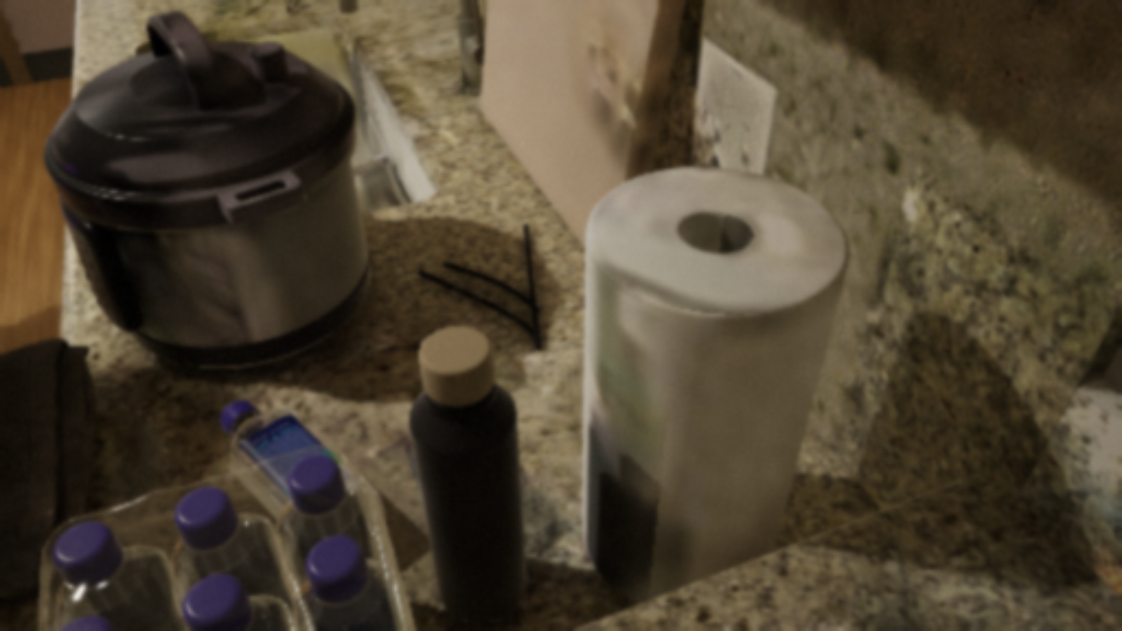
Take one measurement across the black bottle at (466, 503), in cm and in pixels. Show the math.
Physical size ≈ 6.3 cm
Edge pixels: (423, 507), (521, 499)
Apparent size = sqrt((521 - 423)^2 + (507 - 499)^2) = 98 px
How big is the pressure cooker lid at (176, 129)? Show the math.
Physical size ≈ 22.8 cm
Edge pixels: (74, 97), (332, 179)
Apparent size = sqrt((332 - 74)^2 + (179 - 97)^2) = 271 px
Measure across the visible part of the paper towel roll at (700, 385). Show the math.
Physical size ≈ 14.3 cm
Edge pixels: (583, 384), (817, 387)
Apparent size = sqrt((817 - 583)^2 + (387 - 384)^2) = 234 px
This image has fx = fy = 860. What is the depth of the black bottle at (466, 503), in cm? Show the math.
Distance = focal length * physical size / apparent size = 860 * 6.3 / 98 = 55.3 cm
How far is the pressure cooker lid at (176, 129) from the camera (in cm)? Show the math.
Distance = focal length * physical size / apparent size = 860 * 22.8 / 271 = 72.4 cm
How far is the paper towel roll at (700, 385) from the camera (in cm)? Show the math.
Distance = focal length * physical size / apparent size = 860 * 14.3 / 234 = 52.6 cm
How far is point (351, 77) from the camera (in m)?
1.582
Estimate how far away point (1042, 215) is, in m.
0.481
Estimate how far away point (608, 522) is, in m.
0.599
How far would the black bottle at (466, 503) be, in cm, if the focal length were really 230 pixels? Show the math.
Distance = focal length * physical size / apparent size = 230 * 6.3 / 98 = 14.8 cm
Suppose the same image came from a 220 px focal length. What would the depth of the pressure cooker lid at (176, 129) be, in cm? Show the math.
Distance = focal length * physical size / apparent size = 220 * 22.8 / 271 = 18.5 cm
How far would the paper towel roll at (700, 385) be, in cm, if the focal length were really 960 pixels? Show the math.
Distance = focal length * physical size / apparent size = 960 * 14.3 / 234 = 58.7 cm
